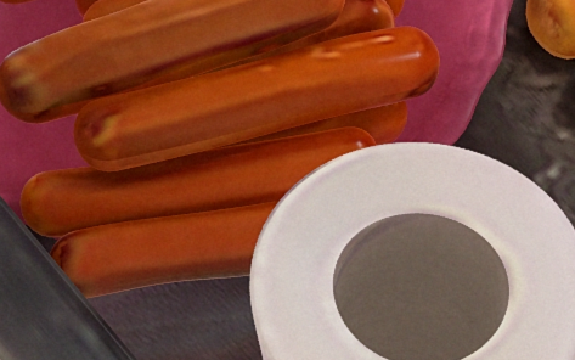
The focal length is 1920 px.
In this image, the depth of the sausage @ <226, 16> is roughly 24.1 in.
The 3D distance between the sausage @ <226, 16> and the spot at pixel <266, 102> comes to 1.2 in.
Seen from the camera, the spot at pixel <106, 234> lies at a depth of 24.1 in.
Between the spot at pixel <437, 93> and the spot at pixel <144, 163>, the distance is 4.2 in.
